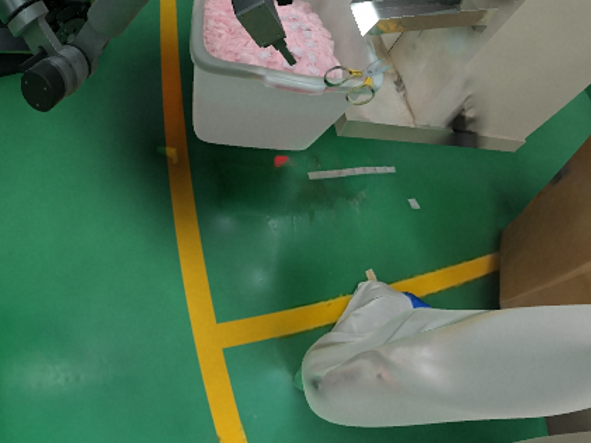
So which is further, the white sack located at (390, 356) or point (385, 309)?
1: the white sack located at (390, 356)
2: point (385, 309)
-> 2
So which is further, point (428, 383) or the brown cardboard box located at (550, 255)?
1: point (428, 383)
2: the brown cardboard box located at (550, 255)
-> 2
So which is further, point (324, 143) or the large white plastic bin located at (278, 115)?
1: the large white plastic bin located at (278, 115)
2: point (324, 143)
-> 2
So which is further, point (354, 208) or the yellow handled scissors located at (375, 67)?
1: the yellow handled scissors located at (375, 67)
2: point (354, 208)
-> 2
